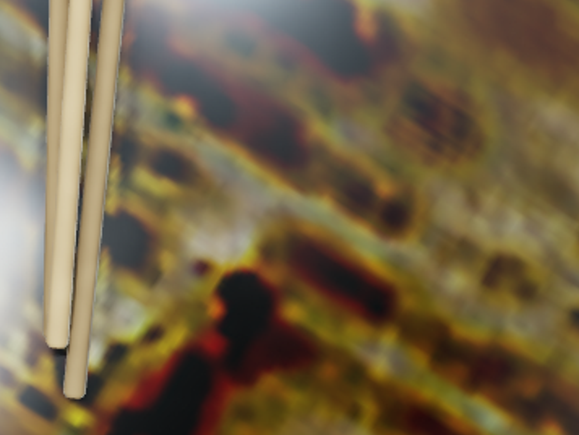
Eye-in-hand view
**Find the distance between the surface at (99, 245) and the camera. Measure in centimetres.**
~19.4 centimetres

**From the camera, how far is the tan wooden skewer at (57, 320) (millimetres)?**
~191 millimetres

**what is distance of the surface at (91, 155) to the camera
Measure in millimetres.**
~193 millimetres

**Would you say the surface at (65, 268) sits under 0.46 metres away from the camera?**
yes

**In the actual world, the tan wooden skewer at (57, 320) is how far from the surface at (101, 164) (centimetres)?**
~1.6 centimetres

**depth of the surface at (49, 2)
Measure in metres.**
~0.193 metres

